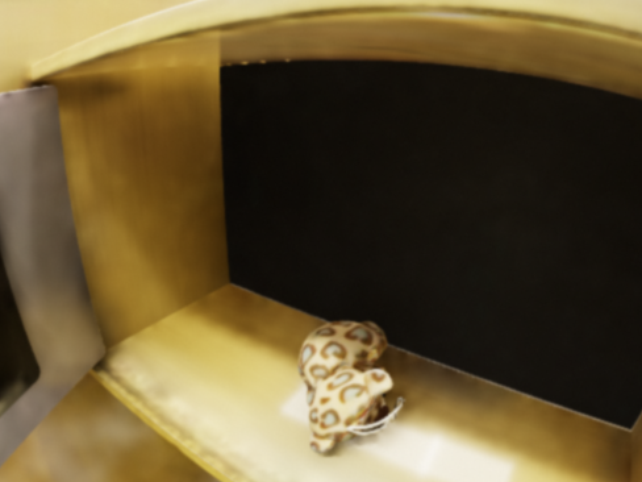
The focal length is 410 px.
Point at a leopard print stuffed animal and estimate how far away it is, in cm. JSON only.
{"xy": [353, 391], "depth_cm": 17.2}
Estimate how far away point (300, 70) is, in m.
0.217
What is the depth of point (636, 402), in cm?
16.8
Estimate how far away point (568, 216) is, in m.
0.164
